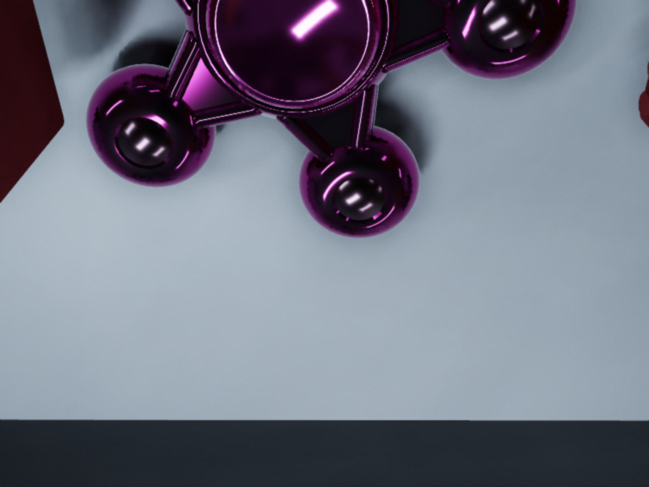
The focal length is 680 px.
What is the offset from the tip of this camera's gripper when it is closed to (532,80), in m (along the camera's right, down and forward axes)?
(0.030, 0.007, 0.006)

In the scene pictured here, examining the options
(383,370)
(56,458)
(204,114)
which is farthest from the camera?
(383,370)

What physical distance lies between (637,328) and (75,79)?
0.115 metres

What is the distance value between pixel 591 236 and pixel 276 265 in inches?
2.30

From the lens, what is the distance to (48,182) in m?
0.119

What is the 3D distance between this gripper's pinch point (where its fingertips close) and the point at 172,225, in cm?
4.9

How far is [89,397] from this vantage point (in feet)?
0.495

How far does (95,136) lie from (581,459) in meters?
0.093

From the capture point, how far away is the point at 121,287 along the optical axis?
5.22 inches

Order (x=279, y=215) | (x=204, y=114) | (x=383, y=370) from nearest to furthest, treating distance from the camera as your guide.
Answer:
1. (x=204, y=114)
2. (x=279, y=215)
3. (x=383, y=370)

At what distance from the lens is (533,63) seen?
94 mm

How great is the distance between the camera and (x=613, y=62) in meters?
0.105

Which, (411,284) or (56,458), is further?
(411,284)

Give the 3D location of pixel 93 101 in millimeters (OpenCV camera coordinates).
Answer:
(-34, -21, 100)

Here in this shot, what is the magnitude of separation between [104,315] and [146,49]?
58 millimetres

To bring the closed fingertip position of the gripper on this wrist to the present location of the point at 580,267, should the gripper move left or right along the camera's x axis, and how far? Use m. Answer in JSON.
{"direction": "right", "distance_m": 0.046}

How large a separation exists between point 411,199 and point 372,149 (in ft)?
0.036

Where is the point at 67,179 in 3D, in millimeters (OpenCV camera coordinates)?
(-45, -11, 119)

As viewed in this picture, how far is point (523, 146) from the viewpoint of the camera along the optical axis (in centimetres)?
11.4

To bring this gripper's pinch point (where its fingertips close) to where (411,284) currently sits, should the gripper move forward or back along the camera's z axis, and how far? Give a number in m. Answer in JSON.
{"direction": "forward", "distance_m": 0.030}

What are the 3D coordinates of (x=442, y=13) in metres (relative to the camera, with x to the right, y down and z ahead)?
(0.016, -0.031, 0.091)

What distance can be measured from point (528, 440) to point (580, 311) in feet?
0.395

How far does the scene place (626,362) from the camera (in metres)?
0.142

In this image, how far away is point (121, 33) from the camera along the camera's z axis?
104mm

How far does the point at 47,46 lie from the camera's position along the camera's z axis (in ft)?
0.345

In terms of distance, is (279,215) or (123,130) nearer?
(123,130)

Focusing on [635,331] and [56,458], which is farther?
[635,331]
